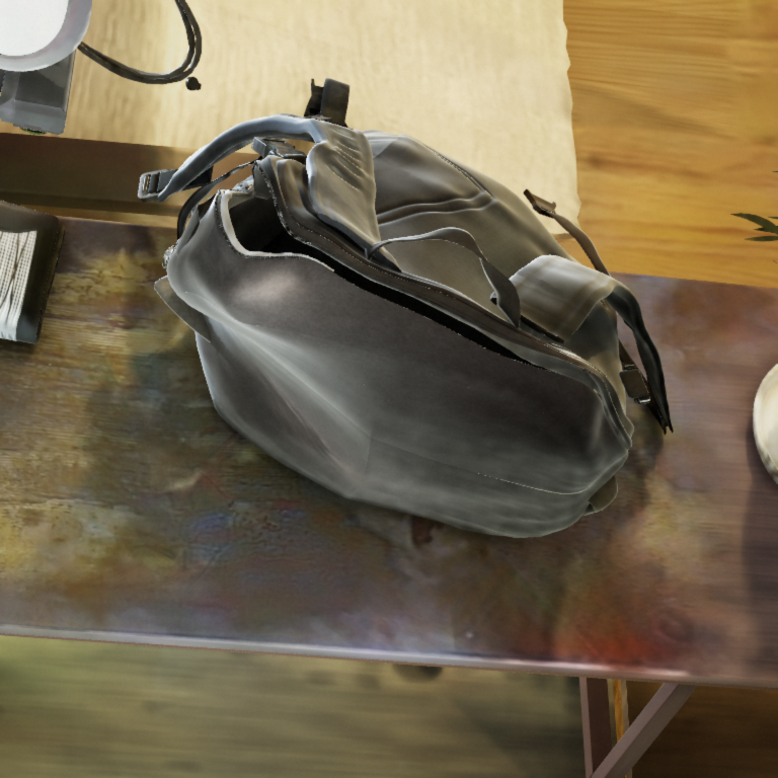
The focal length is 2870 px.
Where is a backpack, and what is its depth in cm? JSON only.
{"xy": [327, 293], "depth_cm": 183.1}
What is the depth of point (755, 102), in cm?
341.9
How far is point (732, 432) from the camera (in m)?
2.270
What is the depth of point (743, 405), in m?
2.284
